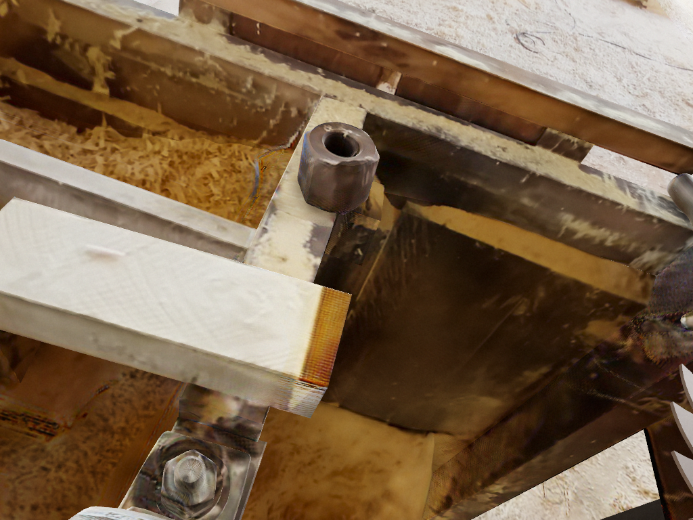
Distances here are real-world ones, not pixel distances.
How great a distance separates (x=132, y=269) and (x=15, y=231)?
1.94 inches

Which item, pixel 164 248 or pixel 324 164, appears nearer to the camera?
pixel 164 248

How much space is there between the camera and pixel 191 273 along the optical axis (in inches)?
7.71

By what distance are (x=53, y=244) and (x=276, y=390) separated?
0.352 ft

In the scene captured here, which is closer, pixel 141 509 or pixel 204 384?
pixel 141 509

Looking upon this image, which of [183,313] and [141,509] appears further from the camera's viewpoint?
[183,313]

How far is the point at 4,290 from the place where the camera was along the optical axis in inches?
6.78

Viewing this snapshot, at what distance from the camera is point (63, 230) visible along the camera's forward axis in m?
0.195

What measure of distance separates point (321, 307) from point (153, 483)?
0.092m

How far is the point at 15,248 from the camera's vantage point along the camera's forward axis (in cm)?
18.5

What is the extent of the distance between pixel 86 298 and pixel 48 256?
26 mm

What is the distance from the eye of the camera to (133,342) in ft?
0.590

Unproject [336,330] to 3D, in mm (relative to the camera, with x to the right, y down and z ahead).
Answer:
(-4, 29, 194)

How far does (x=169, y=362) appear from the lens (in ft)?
0.613

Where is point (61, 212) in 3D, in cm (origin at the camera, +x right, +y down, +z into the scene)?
(-12.2, -2.0, 20.1)

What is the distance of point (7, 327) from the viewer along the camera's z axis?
0.628ft

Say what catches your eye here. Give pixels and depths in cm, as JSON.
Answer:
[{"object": "pale wood block", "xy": [199, 317], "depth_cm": 18.4}, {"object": "dark nut", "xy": [333, 175], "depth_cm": 26.7}]

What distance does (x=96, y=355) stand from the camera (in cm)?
19.5
